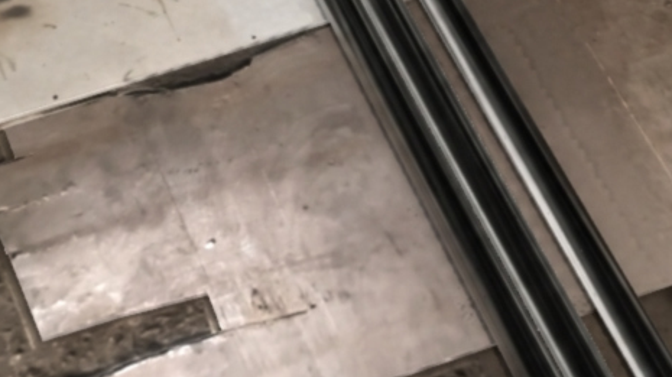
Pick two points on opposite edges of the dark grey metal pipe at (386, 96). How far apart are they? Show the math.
Actual span ≈ 5.2 cm
Edge pixels: (373, 104), (406, 86)
Apparent span = √((406 − 373)² + (104 − 86)²) = 38 px
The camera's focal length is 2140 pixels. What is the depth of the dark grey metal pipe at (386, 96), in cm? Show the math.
Depth = focal length × actual span / apparent span = 2140 × 5.2 / 38 = 292.8 cm
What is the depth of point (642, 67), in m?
2.988
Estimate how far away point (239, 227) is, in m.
2.827
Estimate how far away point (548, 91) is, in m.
2.964
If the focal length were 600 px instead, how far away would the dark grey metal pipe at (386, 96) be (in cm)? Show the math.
Depth = focal length × actual span / apparent span = 600 × 5.2 / 38 = 82.1 cm
